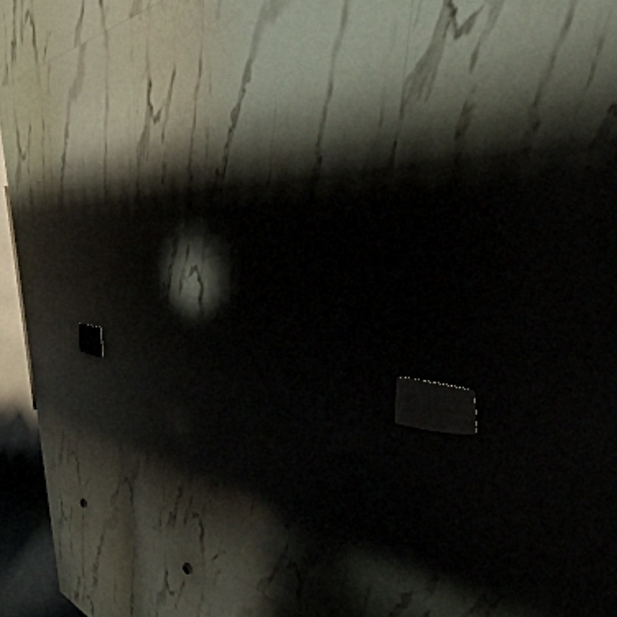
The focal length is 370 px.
the surface at 359,22 distance from viewpoint ... 676 mm
depth of the surface at 275,367 ... 734 mm
closest to lens, the surface at 102,359 or the surface at 604,509 ... The surface at 604,509
camera-to-surface at 35,328 distance ... 1269 mm
the surface at 259,25 distance from viewpoint ... 775 mm
